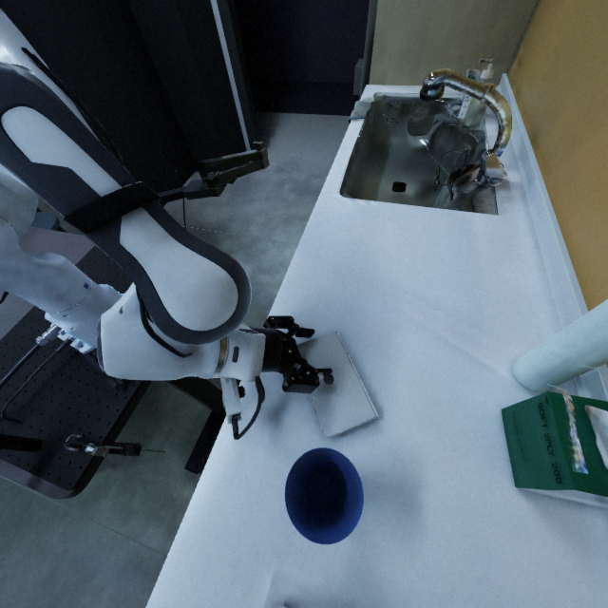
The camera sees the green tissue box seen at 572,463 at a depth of 31.1 centimeters.
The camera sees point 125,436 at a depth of 128.1 centimeters.
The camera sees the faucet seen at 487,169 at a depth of 72.3 centimeters.
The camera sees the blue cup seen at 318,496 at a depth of 40.4 centimeters.
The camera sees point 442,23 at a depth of 110.2 centimeters.
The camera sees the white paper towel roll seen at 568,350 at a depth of 37.7 centimeters.
